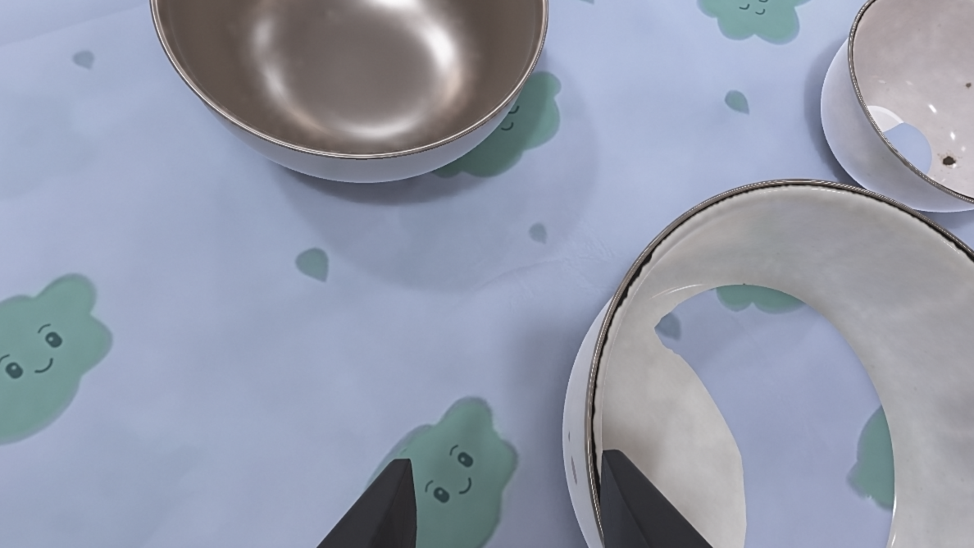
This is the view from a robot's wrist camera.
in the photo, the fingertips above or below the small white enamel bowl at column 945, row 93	below
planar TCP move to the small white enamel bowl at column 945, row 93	22.0cm to the right and 2.8cm up
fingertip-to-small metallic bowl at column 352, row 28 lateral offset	6.2cm to the left
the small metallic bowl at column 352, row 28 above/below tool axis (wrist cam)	6.1cm up
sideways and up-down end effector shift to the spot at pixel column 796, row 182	9.6cm to the right and 1.9cm up
